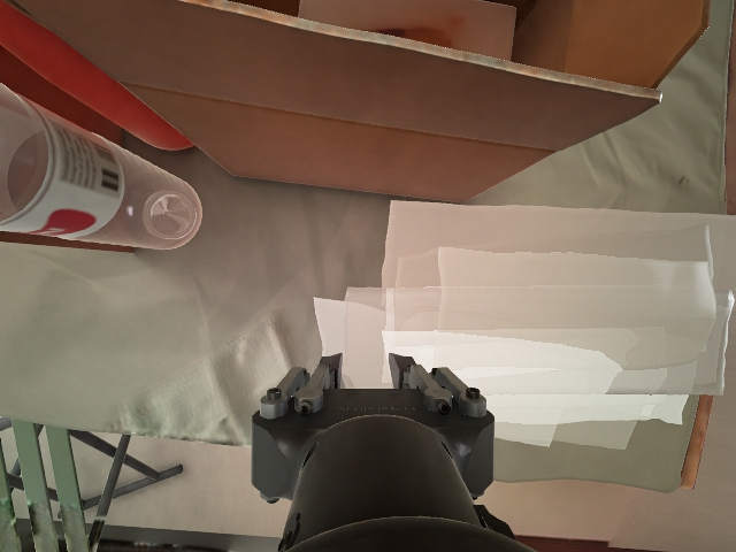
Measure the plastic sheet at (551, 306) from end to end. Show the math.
True size ≈ 25.4 cm
Opposite edges: (440, 299), (716, 318)
Size in the image = √((716 - 440)² + (318 - 299)²) = 277 px
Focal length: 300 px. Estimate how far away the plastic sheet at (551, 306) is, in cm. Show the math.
Distance = focal length × true size / size in the image = 300 × 25.4 / 277 = 27.5 cm
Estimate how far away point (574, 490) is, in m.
0.832
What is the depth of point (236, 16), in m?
0.083
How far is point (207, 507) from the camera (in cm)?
76.7
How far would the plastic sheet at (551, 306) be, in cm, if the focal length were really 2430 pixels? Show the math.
Distance = focal length × true size / size in the image = 2430 × 25.4 / 277 = 222.8 cm
